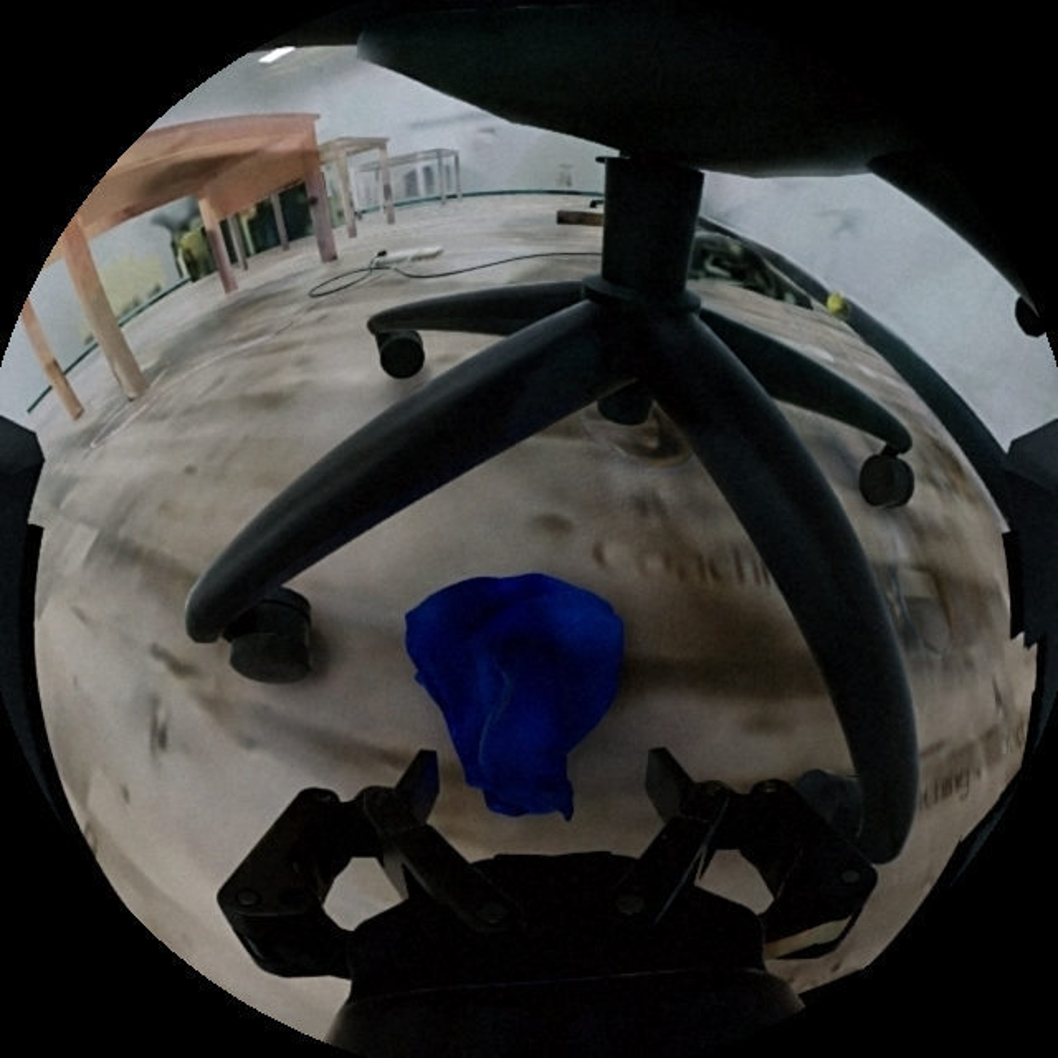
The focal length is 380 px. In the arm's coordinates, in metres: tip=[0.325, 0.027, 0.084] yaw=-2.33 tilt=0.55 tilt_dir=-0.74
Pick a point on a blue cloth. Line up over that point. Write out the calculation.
Blue cloth: pixel (528, 632)
Spot straight below the gripper: (541, 765)
Gap right in the picture ≈ -0.007 m
Gap up in the picture ≈ 0.070 m
Picture right, in the arm's axes = (cos(yaw), sin(yaw)) = (cos(-2.33), sin(-2.33)) = (-0.688, -0.725)
Picture up, in the arm's axes = (-sin(yaw), cos(yaw)) = (0.725, -0.688)
Move = gap right * picture right + gap up * picture up = -0.007 * (-0.688, -0.725) + 0.070 * (0.725, -0.688) = (0.056, -0.043) m
Goal = tip + move = (0.325, 0.027) + (0.056, -0.043) = (0.381, -0.016) m
Distance to move = sqrt(0.056^2 + (-0.043)^2) = 0.071 m
Already lined up (within 0.02 m)? 0.071 >= 0.02, so no
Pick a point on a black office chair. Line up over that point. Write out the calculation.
Black office chair: pixel (599, 346)
Spot straight below the gripper: (541, 765)
Gap right in the picture ≈ 0.033 m
Gap up in the picture ≈ 0.182 m
Picture right, in the arm's axes = (cos(yaw), sin(yaw)) = (cos(-2.33), sin(-2.33)) = (-0.688, -0.725)
Picture up, in the arm's axes = (-sin(yaw), cos(yaw)) = (0.725, -0.688)
Move = gap right * picture right + gap up * picture up = 0.033 * (-0.688, -0.725) + 0.182 * (0.725, -0.688) = (0.109, -0.149) m
Goal = tip + move = (0.325, 0.027) + (0.109, -0.149) = (0.434, -0.122) m
Distance to move = sqrt(0.109^2 + (-0.149)^2) = 0.185 m
Already lined up (within 0.02 m)? 0.185 >= 0.02, so no
